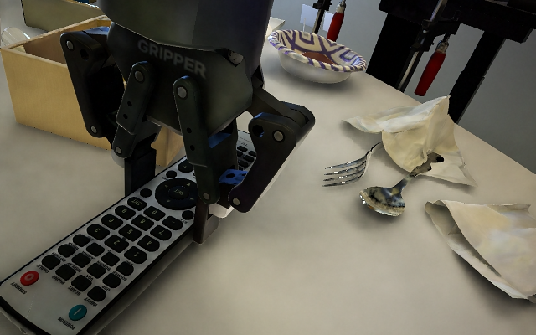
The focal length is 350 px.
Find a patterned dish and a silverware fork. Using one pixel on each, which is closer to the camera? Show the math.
Patterned dish: pixel (350, 62), depth ≈ 54.8 cm
Silverware fork: pixel (361, 173), depth ≈ 32.3 cm
Compare the depths: 32.3 < 54.8
Closer to the camera: silverware fork
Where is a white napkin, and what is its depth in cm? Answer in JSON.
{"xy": [505, 229], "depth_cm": 30.4}
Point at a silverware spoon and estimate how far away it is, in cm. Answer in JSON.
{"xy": [385, 201], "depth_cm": 30.8}
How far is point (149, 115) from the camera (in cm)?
18.7
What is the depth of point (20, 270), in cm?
16.9
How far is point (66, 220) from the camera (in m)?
0.222
